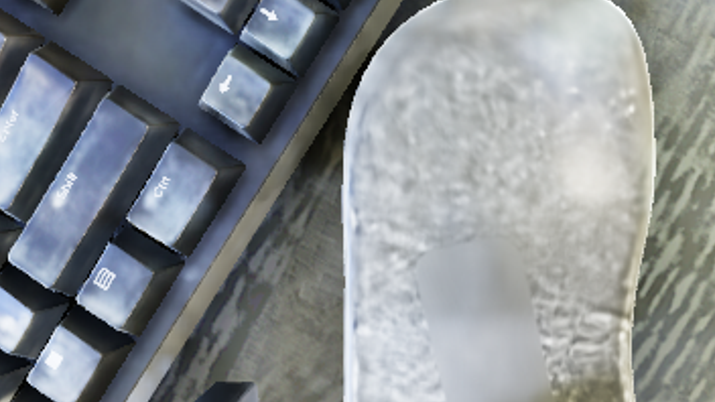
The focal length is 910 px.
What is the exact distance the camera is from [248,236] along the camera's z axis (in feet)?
0.814

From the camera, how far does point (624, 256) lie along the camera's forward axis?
0.638 ft

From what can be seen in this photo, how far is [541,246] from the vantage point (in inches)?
7.62

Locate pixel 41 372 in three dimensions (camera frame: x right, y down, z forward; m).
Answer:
(-0.077, 0.042, 0.233)

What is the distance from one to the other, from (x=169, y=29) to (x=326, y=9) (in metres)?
0.039

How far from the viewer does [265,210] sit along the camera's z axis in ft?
0.808

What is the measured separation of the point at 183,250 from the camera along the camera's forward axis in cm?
23.0

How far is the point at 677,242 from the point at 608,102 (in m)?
0.057

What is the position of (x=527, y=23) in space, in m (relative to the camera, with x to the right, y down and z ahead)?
(0.037, -0.039, 0.197)

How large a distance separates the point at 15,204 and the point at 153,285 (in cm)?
3.8

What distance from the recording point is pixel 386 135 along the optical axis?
0.199 m

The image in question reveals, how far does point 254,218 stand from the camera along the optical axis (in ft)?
0.796

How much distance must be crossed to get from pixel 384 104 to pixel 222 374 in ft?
0.329

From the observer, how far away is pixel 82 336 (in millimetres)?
230
